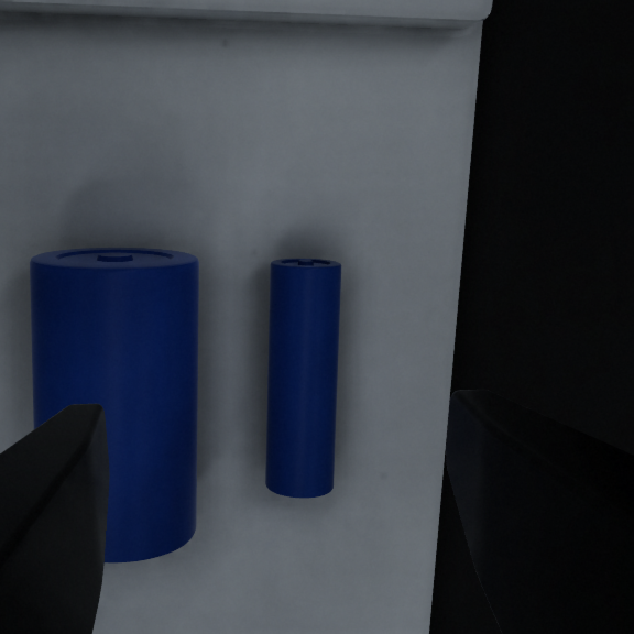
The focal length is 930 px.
**Question:** Estimate the camera's range to the thin blue cylinder at x=313, y=380.
**Answer:** about 19.2 centimetres

**Question:** The thin blue cylinder at x=313, y=380, left of the hand or right of it?
**Answer:** right

**Question:** Q: lateral offset of pixel x=588, y=144 from the end effector's fingertips.
**Answer:** right 7.8 centimetres

**Question:** Along the line the hand is pointing, how far ahead of the fingertips does pixel x=588, y=144 lie?
**Answer:** about 10.4 centimetres

**Question:** Measure how far pixel x=588, y=144 sits above or below the gripper's centerline in the wrist view.
**Answer:** up 1.4 centimetres

